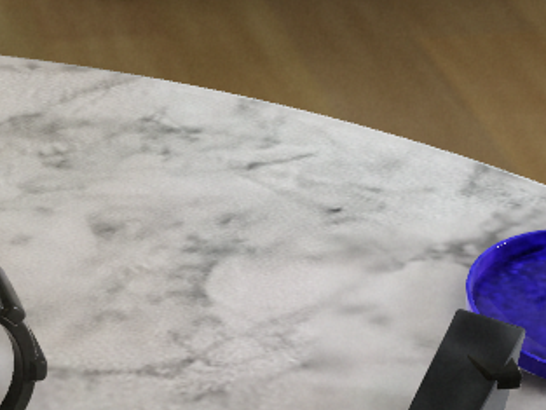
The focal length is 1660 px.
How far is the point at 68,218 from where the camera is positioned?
1.950 ft

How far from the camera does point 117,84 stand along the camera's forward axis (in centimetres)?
68.5

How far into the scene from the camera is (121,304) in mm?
551

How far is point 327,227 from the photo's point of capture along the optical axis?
1.962 feet

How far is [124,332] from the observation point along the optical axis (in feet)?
1.763

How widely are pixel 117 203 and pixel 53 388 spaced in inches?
4.38

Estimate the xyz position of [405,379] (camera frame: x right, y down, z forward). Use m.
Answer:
(0.041, 0.054, 0.524)

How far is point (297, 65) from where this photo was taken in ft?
7.553

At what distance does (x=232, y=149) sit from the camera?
2.111 feet

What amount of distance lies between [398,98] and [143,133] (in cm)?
160.3

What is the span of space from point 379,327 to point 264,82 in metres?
1.718

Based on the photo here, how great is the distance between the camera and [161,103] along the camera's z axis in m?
0.673

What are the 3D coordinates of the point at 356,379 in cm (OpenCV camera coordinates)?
(2.6, 5.4, 52.3)

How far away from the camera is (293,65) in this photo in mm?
2302

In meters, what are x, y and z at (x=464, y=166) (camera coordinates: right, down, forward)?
(0.072, -0.015, 0.640)

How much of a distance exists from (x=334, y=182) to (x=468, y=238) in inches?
2.28

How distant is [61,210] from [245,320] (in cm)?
9.2
